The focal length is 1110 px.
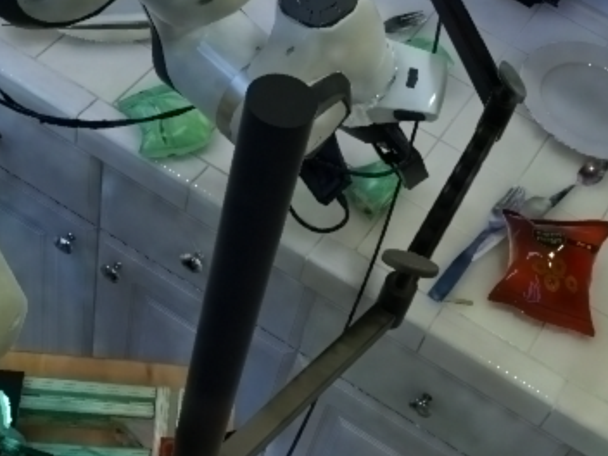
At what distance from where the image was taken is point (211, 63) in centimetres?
98.1

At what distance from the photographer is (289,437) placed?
155.4 cm

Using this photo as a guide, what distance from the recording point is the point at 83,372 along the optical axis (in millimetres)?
1241

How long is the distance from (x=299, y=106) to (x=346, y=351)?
418mm

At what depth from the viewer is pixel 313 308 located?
132.4cm

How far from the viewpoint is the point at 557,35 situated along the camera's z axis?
153.5cm

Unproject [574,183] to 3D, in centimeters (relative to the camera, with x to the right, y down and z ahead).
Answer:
(33.4, -5.4, 135.6)

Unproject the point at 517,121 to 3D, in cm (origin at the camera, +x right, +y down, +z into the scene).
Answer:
(27.5, -13.7, 141.8)

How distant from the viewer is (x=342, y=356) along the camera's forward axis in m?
0.82

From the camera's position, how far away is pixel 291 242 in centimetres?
124.0

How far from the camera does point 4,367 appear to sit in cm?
122.9
